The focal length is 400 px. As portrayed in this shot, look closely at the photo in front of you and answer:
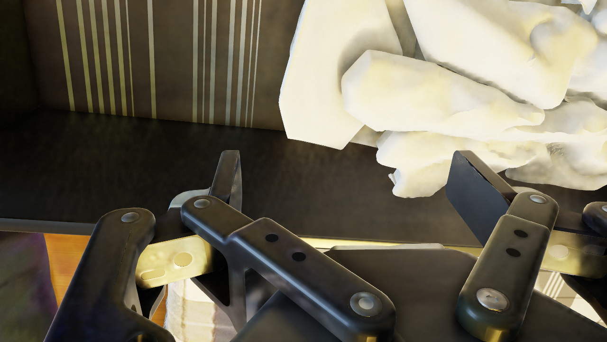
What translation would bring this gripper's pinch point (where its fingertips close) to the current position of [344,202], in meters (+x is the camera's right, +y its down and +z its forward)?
(0.010, 0.026, 0.084)

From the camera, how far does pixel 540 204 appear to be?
118 mm

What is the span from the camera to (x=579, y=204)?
11.86 inches

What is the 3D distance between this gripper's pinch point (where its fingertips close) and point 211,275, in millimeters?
80

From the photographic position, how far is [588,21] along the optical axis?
0.238 m

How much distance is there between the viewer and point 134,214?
0.107 meters

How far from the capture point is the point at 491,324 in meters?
0.074

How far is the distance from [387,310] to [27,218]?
0.200 m

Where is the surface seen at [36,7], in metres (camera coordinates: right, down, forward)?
(-0.201, -0.123, 0.301)

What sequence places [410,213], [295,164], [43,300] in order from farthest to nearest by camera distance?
[43,300], [295,164], [410,213]

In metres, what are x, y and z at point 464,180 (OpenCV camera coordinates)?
(0.061, 0.004, 0.152)

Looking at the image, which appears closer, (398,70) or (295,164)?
(398,70)

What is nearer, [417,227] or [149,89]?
[417,227]

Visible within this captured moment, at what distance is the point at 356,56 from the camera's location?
224mm

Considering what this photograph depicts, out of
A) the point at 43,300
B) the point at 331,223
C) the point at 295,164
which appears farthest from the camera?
the point at 43,300

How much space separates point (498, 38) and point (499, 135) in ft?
0.189

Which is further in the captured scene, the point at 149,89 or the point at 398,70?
the point at 149,89

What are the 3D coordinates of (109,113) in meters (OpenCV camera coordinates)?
(-0.166, -0.049, 0.341)

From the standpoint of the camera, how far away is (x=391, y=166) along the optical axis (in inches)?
9.56

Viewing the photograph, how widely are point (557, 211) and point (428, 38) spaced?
0.440ft

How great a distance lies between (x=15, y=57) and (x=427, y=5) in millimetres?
291

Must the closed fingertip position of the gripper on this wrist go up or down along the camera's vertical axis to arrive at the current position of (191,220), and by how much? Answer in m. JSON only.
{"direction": "down", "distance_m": 0.019}

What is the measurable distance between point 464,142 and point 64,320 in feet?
0.755

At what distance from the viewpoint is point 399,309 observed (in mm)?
83

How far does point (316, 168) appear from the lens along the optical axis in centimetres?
29.8

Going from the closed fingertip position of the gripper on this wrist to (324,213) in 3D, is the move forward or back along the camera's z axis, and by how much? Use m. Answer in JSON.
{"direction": "forward", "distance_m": 0.069}

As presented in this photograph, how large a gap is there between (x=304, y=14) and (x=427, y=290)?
0.147m
